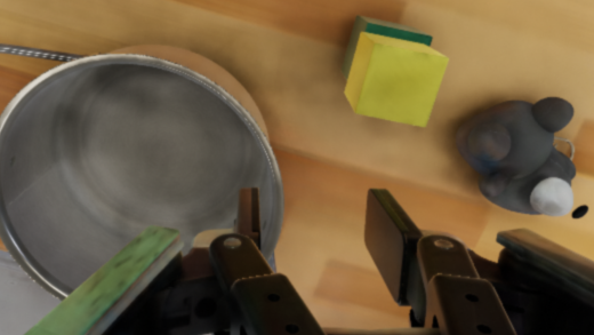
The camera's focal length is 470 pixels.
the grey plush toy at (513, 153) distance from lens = 218 millimetres.
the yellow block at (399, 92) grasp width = 37 millimetres.
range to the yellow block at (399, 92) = 183 millimetres.
